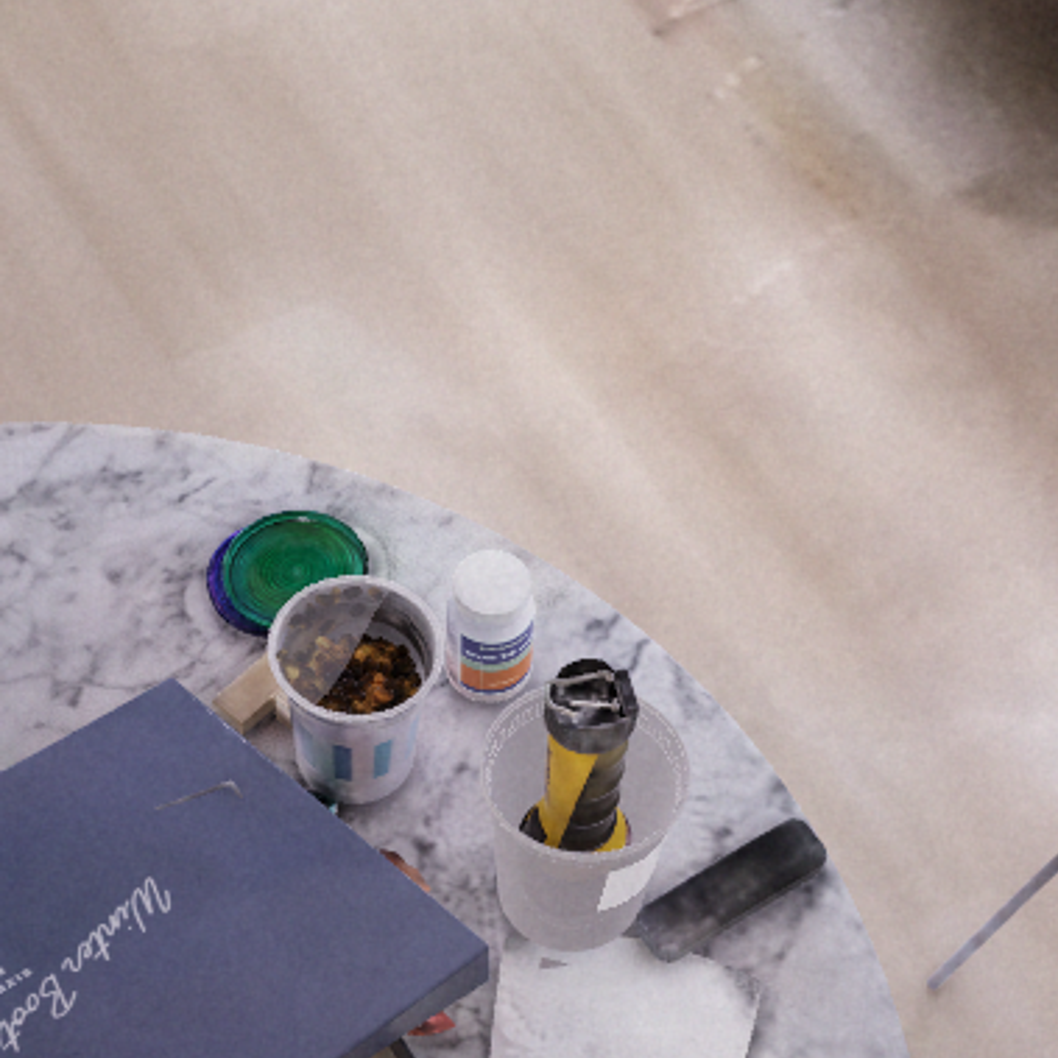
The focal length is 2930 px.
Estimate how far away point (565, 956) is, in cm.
173.0
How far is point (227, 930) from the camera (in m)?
1.56
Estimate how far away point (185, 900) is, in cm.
157.3
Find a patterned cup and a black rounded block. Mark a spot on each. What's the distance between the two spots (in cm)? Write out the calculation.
Patterned cup: at (328, 760), depth ≈ 171.9 cm
Black rounded block: at (785, 852), depth ≈ 177.1 cm
Gap across the image ≈ 27.3 cm
Depth gap = 177.1 - 171.9 = 5.2 cm
Distance = √(gap across the image² + depth gap²) = √(27.3² + 5.2²) = 27.8 cm
